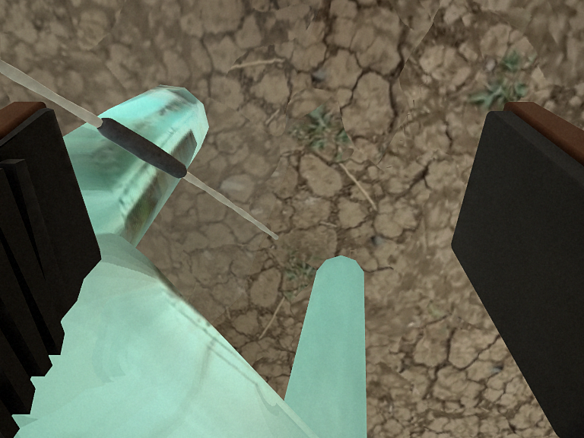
**what depth is the spot at x=65, y=318 at
Write numbers in words.**
Sixteen centimetres.

**Estimate how far from the lens the spot at x=478, y=173 is. Write numbers in words.**
Seven centimetres.

**Distance of the spot at x=111, y=126 from the lens? Write numbers in words.**
Fourteen centimetres.

